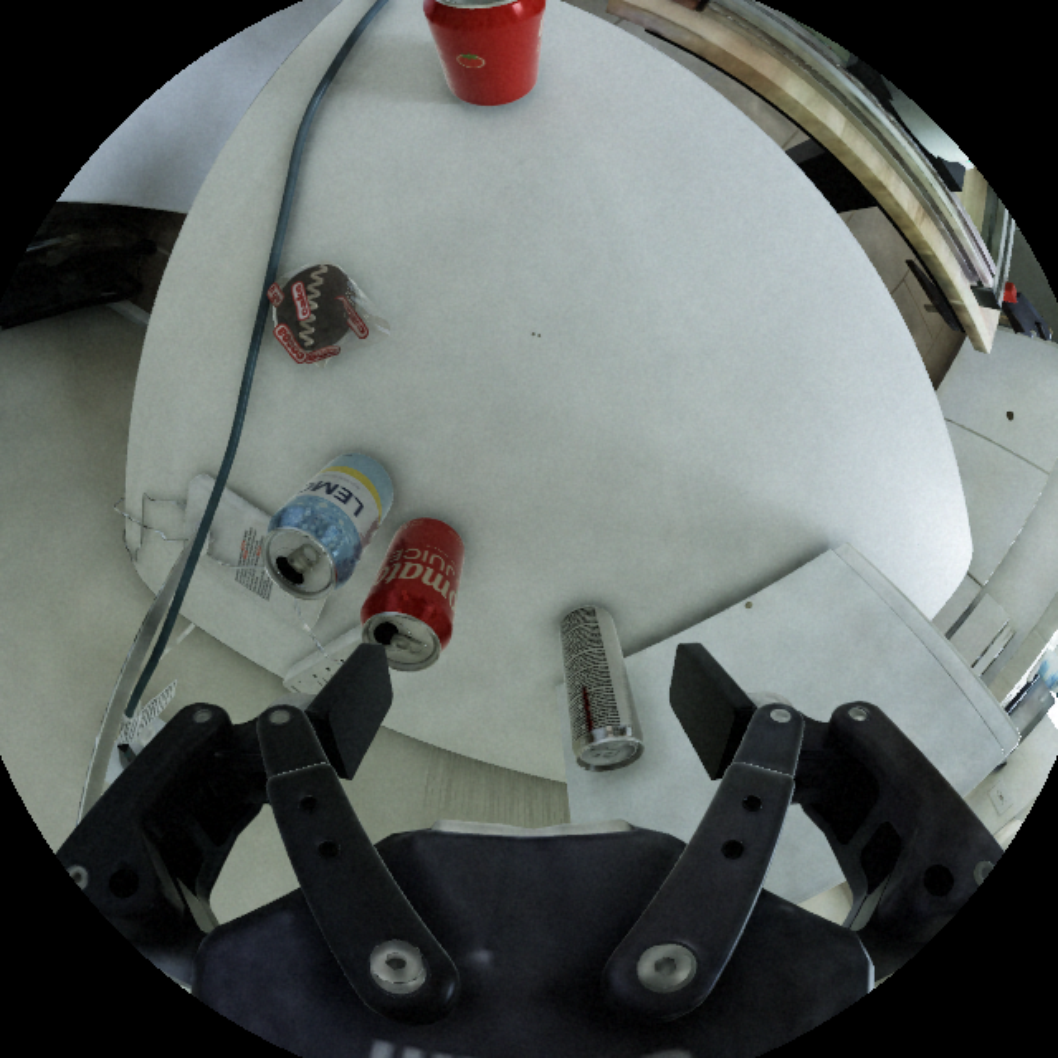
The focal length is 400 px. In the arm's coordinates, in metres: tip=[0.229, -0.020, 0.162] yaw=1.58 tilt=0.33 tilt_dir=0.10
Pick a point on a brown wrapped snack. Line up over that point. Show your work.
Brown wrapped snack: at (323, 319)
Where the gripper would land: (520, 448)
Offset right in the image ≈ -0.133 m
Offset up in the image ≈ 0.111 m
Image right, in the arm's axes = (cos(yaw), sin(yaw)) = (cos(1.58), sin(1.58)) = (-0.009, 1.000)
Image up, in the arm's axes = (-sin(yaw), cos(yaw)) = (-1.000, -0.009)
Move = offset right * image right + offset up * image up = -0.133 * (-0.009, 1.000) + 0.111 * (-1.000, -0.009) = (-0.110, -0.134) m
Goal = tip + move = (0.229, -0.020) + (-0.110, -0.134) = (0.119, -0.154) m
Length of the move = sqrt((-0.110)^2 + (-0.134)^2) = 0.173 m
Lined up before moving (within 0.02 m)? 0.173 >= 0.02, so no
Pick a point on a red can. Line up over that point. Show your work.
Red can: at (430, 572)
Where the gripper would land: (520, 448)
Offset right in the image ≈ -0.063 m
Offset up in the image ≈ -0.061 m
Image right, in the arm's axes = (cos(yaw), sin(yaw)) = (cos(1.58), sin(1.58)) = (-0.009, 1.000)
Image up, in the arm's axes = (-sin(yaw), cos(yaw)) = (-1.000, -0.009)
Move = offset right * image right + offset up * image up = -0.063 * (-0.009, 1.000) + (-0.061) * (-1.000, -0.009) = (0.062, -0.062) m
Goal = tip + move = (0.229, -0.020) + (0.062, -0.062) = (0.291, -0.082) m
Length of the move = sqrt(0.062^2 + (-0.062)^2) = 0.088 m
Lined up before moving (within 0.02 m)? 0.088 >= 0.02, so no
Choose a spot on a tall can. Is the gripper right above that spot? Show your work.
Tall can: at (609, 714)
Where the gripper would land: (520, 448)
Offset right in the image ≈ 0.063 m
Offset up in the image ≈ -0.158 m
Image right, in the arm's axes = (cos(yaw), sin(yaw)) = (cos(1.58), sin(1.58)) = (-0.009, 1.000)
Image up, in the arm's axes = (-sin(yaw), cos(yaw)) = (-1.000, -0.009)
Move = offset right * image right + offset up * image up = 0.063 * (-0.009, 1.000) + (-0.158) * (-1.000, -0.009) = (0.157, 0.064) m
Goal = tip + move = (0.229, -0.020) + (0.157, 0.064) = (0.386, 0.044) m
Length of the move = sqrt(0.157^2 + 0.064^2) = 0.170 m
Lined up (within 0.02 m)? 0.170 >= 0.02, so no
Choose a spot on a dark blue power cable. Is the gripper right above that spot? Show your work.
Dark blue power cable: at (268, 278)
Where the gripper would land: (520, 448)
Offset right in the image ≈ -0.189 m
Offset up in the image ≈ 0.154 m
Image right, in the arm's axes = (cos(yaw), sin(yaw)) = (cos(1.58), sin(1.58)) = (-0.009, 1.000)
Image up, in the arm's axes = (-sin(yaw), cos(yaw)) = (-1.000, -0.009)
Move = offset right * image right + offset up * image up = -0.189 * (-0.009, 1.000) + 0.154 * (-1.000, -0.009) = (-0.152, -0.190) m
Goal = tip + move = (0.229, -0.020) + (-0.152, -0.190) = (0.077, -0.210) m
Length of the move = sqrt((-0.152)^2 + (-0.190)^2) = 0.243 m
Lined up (within 0.02 m)? 0.243 >= 0.02, so no
